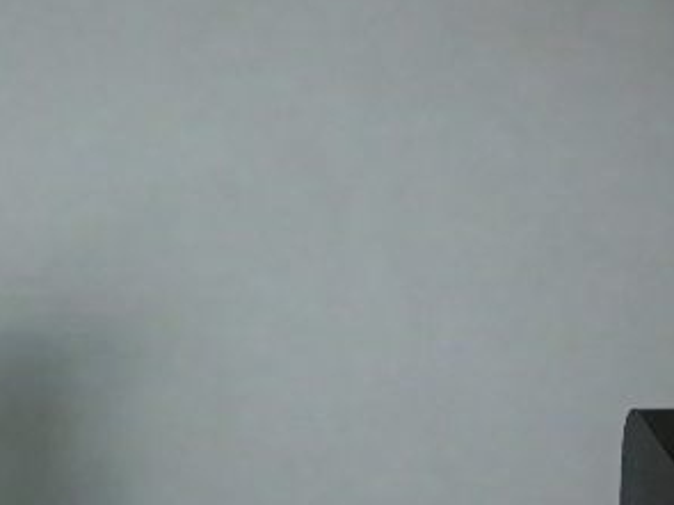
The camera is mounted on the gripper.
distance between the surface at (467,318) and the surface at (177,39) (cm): 5
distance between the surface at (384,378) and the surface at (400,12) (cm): 5
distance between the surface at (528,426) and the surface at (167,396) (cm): 5
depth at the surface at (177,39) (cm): 23
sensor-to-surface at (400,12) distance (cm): 25
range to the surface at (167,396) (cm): 22
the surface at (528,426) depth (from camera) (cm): 23
